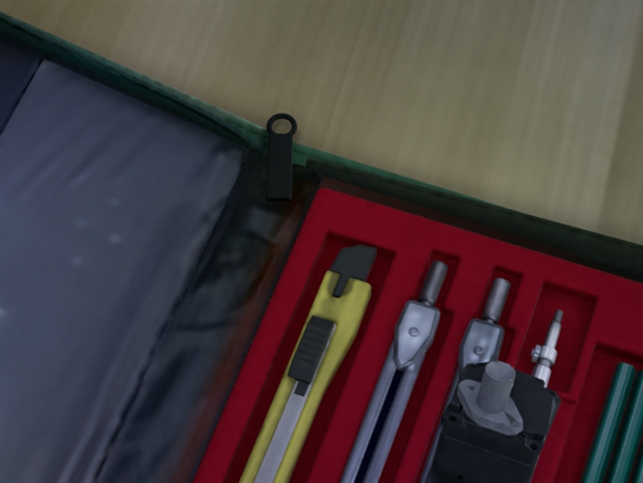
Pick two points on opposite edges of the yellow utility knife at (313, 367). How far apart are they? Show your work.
Physical size ≈ 1.6 cm
Edge pixels: (290, 358), (333, 376)
Apparent size = √((333 − 290)² + (376 − 358)²) = 47 px
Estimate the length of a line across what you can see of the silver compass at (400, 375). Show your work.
Physical size ≈ 1.2 cm
Edge pixels: (382, 369), (415, 381)
Apparent size = √((415 − 382)² + (381 − 369)²) = 35 px
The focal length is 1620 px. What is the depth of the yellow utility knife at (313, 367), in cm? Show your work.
Distance = focal length × physical size ÷ apparent size = 1620 × 1.6 ÷ 47 = 55.1 cm
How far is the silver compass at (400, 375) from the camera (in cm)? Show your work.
Distance = focal length × physical size ÷ apparent size = 1620 × 1.2 ÷ 35 = 55.5 cm
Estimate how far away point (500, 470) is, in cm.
40.2
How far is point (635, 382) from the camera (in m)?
0.535
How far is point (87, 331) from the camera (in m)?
0.537
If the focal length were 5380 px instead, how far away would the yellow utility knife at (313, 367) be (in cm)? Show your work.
Distance = focal length × physical size ÷ apparent size = 5380 × 1.6 ÷ 47 = 183.1 cm
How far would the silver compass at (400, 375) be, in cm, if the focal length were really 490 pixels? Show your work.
Distance = focal length × physical size ÷ apparent size = 490 × 1.2 ÷ 35 = 16.8 cm
